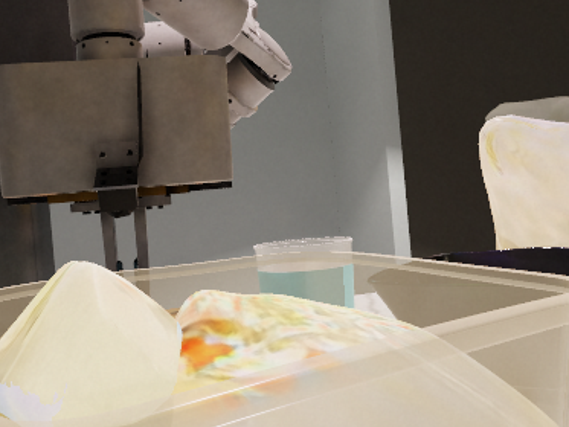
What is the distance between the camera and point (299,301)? Point (299,301) has a depth from the camera of 10.6 inches.
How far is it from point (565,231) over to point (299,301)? The actual distance between point (565,231) and point (299,301) is close to 11.8 inches.
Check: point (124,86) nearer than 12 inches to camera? nope
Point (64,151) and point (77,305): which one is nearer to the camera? Between point (77,305) and point (64,151), the nearer to the camera turns out to be point (77,305).
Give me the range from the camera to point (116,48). From the viewpoint of this photo, point (116,48) is 15.6 inches away.
